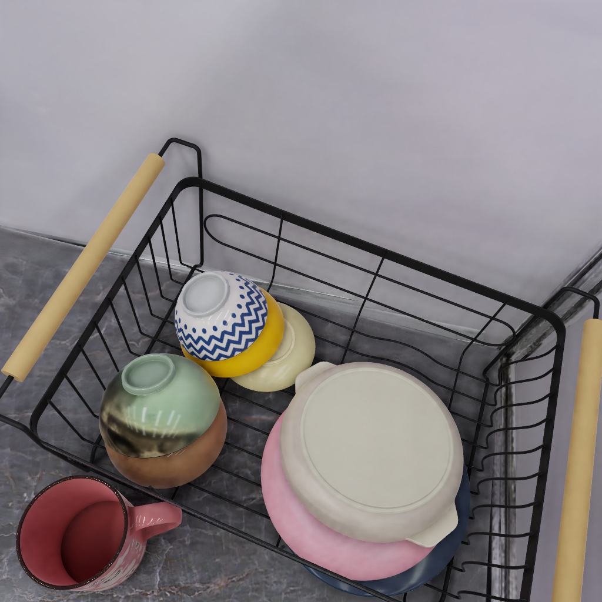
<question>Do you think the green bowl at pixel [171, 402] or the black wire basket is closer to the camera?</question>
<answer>The black wire basket is in front.</answer>
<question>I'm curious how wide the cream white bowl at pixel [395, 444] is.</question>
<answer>Maybe 185 millimetres.</answer>
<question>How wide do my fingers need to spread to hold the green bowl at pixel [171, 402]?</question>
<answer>114 millimetres or so.</answer>
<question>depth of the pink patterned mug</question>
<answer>The camera is 555 millimetres from the pink patterned mug.</answer>
